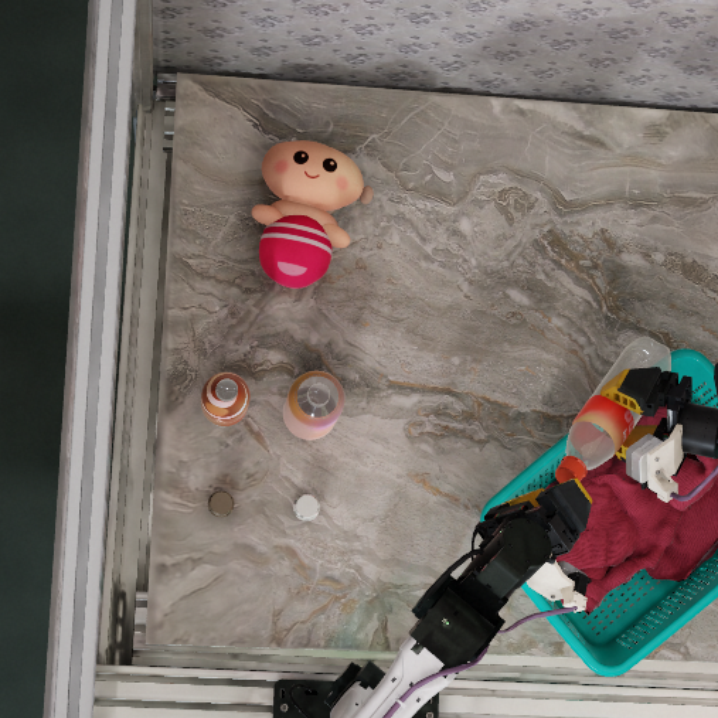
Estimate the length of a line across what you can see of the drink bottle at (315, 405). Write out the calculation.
True size ≈ 6.5 cm
Edge pixels: (287, 395), (339, 415)
Apparent size = √((339 − 287)² + (415 − 395)²) = 56 px
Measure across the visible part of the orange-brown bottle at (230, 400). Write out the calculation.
True size ≈ 5.7 cm
Edge pixels: (201, 400), (248, 400)
Apparent size = 248 − 201 = 47 px
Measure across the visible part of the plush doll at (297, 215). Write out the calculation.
True size ≈ 17.4 cm
Edge pixels: (267, 275), (333, 148)
Apparent size = √((333 − 267)² + (275 − 148)²) = 143 px
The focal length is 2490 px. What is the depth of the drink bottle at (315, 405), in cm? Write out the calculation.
Depth = focal length × true size ÷ apparent size = 2490 × 6.5 ÷ 56 = 289.0 cm
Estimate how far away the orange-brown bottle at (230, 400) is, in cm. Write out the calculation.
Depth = focal length × true size ÷ apparent size = 2490 × 5.7 ÷ 47 = 302.0 cm
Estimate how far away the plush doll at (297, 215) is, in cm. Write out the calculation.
Depth = focal length × true size ÷ apparent size = 2490 × 17.4 ÷ 143 = 303.0 cm
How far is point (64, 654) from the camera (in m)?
2.01
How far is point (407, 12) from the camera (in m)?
2.83
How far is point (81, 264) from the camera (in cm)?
212.7
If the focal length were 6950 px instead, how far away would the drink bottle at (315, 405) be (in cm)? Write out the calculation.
Depth = focal length × true size ÷ apparent size = 6950 × 6.5 ÷ 56 = 806.7 cm
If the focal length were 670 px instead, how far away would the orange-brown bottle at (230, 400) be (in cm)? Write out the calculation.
Depth = focal length × true size ÷ apparent size = 670 × 5.7 ÷ 47 = 81.3 cm
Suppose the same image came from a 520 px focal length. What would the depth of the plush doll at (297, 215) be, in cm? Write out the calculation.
Depth = focal length × true size ÷ apparent size = 520 × 17.4 ÷ 143 = 63.3 cm
